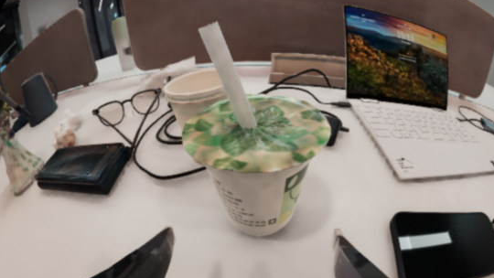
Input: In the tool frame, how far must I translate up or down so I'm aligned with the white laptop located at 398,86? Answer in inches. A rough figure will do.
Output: up: 3
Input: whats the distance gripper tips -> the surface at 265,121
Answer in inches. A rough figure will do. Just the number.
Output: 3
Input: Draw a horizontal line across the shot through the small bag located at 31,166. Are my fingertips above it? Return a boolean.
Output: false
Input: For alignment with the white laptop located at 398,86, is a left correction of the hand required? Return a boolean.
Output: false
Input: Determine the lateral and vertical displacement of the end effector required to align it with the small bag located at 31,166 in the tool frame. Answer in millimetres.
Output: left: 423, then down: 15
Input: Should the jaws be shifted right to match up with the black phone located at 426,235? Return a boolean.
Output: true
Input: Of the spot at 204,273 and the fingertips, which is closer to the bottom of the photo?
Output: the spot at 204,273
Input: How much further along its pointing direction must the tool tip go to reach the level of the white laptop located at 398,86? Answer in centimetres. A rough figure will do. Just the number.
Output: 32
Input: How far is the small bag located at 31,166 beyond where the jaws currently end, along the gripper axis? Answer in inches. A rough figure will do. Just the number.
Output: 4
